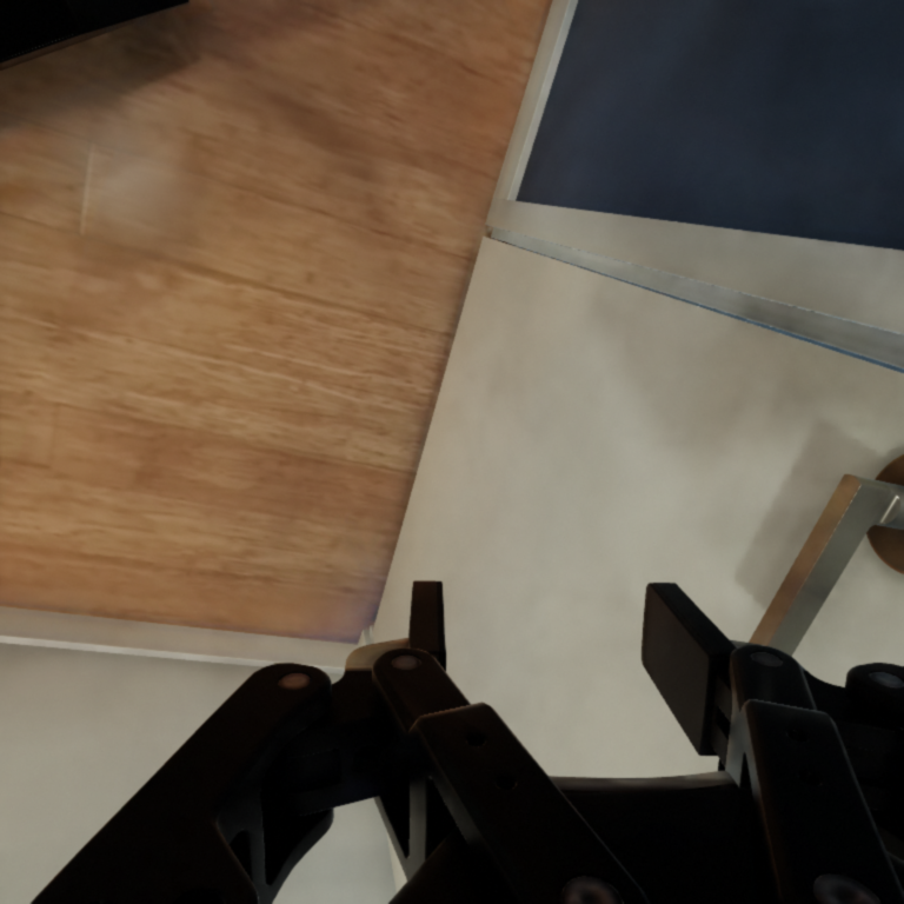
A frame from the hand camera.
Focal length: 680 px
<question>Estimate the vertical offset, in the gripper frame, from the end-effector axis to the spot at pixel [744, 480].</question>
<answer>1.6 in down.</answer>
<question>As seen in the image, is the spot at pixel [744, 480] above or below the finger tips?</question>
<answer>Above.</answer>
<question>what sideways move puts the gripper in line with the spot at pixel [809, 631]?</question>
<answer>7.8 in right.</answer>
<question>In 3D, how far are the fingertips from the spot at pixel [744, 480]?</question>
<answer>14.1 in.</answer>
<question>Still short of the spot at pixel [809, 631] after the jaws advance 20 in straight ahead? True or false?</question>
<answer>False.</answer>
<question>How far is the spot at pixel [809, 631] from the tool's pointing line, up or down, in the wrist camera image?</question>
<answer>4.4 in down.</answer>
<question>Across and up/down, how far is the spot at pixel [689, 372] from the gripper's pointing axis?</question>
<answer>7.3 in right, then 1.1 in up.</answer>
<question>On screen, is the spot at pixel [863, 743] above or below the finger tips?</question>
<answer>Below.</answer>
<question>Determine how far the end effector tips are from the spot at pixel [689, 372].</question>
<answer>17.1 in.</answer>
